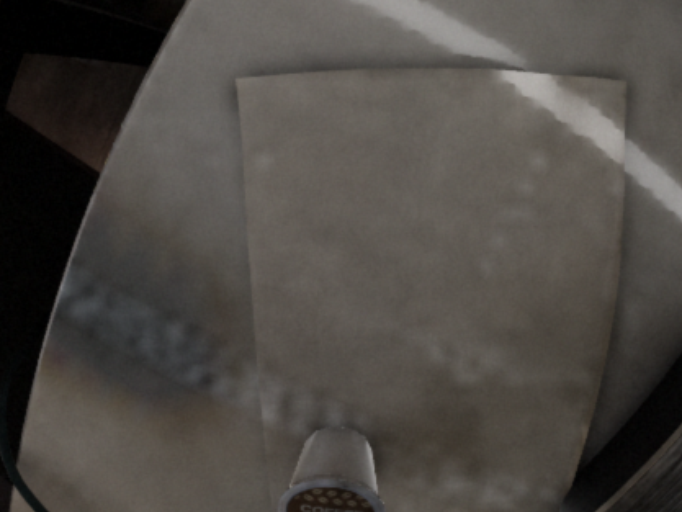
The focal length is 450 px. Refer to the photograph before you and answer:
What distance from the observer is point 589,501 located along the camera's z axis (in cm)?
20.4

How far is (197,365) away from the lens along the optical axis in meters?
0.215

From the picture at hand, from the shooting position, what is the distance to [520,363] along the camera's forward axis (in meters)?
0.204

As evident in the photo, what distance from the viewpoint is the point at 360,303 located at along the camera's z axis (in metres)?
0.198

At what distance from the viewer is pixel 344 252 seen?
0.191 m

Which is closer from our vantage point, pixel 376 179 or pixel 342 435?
pixel 376 179

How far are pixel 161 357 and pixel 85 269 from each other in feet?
0.196

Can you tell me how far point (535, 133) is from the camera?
0.559 feet

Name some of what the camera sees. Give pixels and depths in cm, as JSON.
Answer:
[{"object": "flat rectangular sheet", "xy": [381, 190], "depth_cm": 18.2}, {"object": "coffee pod", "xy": [318, 486], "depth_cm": 17.7}]

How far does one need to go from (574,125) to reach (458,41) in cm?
6.0

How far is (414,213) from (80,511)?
0.325 m

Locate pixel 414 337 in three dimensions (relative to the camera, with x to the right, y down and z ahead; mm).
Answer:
(34, 37, 202)

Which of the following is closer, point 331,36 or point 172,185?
point 331,36

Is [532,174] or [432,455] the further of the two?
[432,455]

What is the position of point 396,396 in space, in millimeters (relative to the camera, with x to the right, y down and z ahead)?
(28, 68, 212)

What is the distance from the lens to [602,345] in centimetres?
19.6

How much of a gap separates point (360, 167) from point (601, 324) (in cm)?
13.8

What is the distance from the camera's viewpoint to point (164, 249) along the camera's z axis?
196 millimetres
